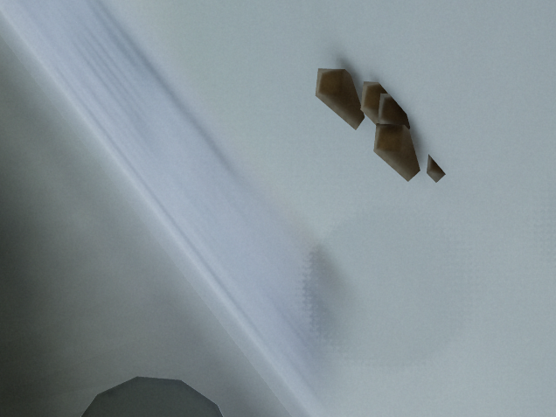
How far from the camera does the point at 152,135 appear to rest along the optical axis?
0.344m

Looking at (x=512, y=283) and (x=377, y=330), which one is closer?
(x=512, y=283)

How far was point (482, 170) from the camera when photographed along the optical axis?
0.203 meters

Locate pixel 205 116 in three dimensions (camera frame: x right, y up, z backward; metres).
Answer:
(-0.010, 0.012, -0.299)

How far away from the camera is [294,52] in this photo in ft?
0.776

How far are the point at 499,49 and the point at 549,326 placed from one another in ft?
0.149

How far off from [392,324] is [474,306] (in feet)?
0.136

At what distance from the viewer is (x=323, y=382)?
13.66 inches

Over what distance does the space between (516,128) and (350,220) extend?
7.6cm

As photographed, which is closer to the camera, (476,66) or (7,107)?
(476,66)

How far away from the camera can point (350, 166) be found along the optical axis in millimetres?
246

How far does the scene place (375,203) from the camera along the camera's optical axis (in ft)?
0.808

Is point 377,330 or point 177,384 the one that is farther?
point 177,384

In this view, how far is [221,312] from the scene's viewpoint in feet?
1.267

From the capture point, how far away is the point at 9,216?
0.396 meters

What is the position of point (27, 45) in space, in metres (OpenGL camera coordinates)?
(-0.045, 0.029, -0.398)

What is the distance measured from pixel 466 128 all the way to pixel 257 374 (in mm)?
190
